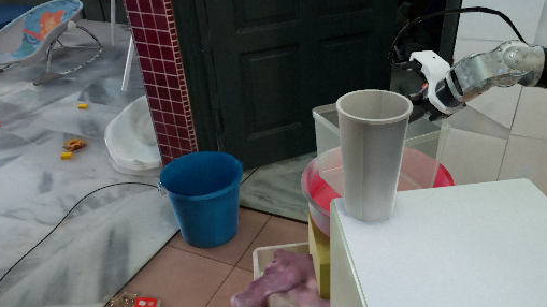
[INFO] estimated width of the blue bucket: 24.4cm
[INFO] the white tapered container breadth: 7.4cm
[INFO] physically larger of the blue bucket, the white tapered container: the blue bucket
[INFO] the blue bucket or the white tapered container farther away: the blue bucket
